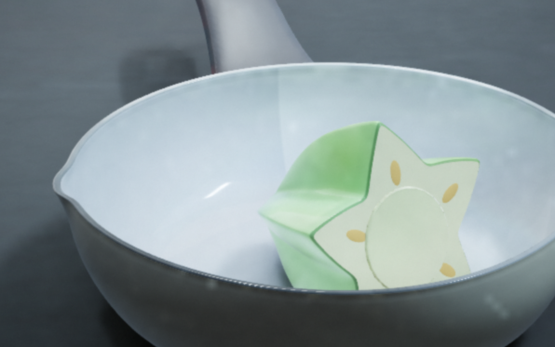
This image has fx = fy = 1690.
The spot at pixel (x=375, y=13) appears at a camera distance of fifty-six centimetres.
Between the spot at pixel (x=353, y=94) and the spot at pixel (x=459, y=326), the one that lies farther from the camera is the spot at pixel (x=353, y=94).
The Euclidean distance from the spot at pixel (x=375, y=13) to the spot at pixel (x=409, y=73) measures thirteen centimetres.
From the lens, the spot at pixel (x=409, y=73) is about forty-three centimetres away.
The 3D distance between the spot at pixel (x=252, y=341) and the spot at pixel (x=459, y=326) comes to four centimetres.
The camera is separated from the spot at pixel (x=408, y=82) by forty-three centimetres.
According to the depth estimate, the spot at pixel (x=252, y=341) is thirty-four centimetres from the camera.
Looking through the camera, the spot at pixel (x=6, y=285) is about forty centimetres away.
